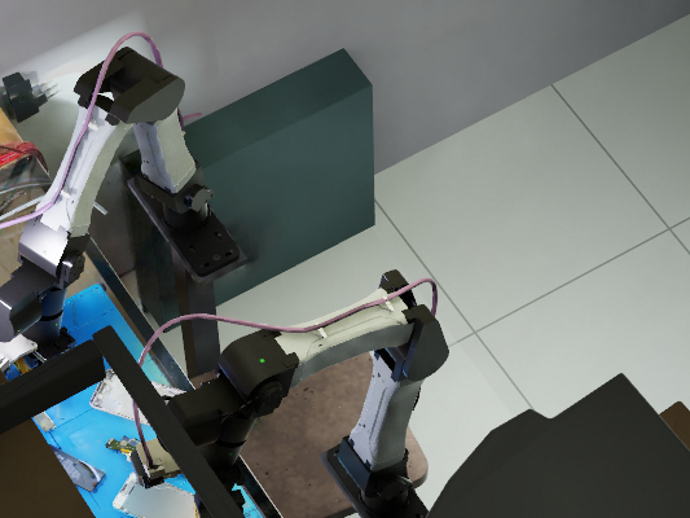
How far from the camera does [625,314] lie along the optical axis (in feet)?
16.56

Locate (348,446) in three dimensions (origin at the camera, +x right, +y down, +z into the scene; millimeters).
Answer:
(5, 244, 3872)

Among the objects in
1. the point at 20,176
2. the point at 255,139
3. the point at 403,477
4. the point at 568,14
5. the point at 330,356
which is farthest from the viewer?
the point at 568,14

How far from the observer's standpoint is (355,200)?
16.605 ft

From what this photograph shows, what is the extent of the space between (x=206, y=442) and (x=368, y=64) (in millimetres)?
1518

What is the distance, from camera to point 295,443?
4348 millimetres

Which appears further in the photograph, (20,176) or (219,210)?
(219,210)

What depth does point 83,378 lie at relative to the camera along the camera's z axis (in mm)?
3182

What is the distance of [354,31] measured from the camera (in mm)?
4857

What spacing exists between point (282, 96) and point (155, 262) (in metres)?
0.34

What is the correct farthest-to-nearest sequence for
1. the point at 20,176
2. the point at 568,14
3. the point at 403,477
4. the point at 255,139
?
the point at 568,14 > the point at 255,139 > the point at 20,176 > the point at 403,477

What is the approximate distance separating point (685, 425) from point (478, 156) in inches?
89.31

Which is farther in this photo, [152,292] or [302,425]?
[152,292]

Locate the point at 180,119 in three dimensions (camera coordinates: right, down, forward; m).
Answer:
(-0.224, -0.190, 4.054)

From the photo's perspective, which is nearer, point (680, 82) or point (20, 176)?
point (20, 176)

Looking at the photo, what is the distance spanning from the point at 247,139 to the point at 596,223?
0.71 meters

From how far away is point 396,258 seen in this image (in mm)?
5121

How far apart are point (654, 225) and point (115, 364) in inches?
84.53

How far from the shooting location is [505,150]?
17.200 feet

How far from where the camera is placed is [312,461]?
4331 millimetres

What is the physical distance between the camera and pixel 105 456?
405.3 cm

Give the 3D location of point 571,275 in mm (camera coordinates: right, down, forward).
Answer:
(389, 28, 5093)

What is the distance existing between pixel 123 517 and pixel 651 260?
142.3cm
